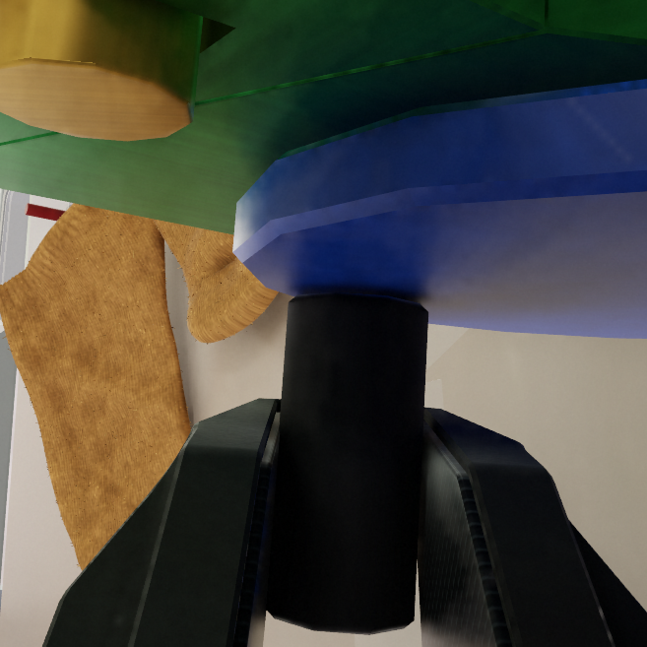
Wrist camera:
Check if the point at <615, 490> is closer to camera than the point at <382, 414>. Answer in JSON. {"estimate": false}
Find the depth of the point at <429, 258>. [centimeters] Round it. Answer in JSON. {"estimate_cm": 8}
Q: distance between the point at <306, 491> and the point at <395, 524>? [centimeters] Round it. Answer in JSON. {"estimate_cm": 1}
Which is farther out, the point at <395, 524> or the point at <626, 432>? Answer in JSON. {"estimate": "point at <626, 432>"}
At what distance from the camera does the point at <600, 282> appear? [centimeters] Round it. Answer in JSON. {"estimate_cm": 8}
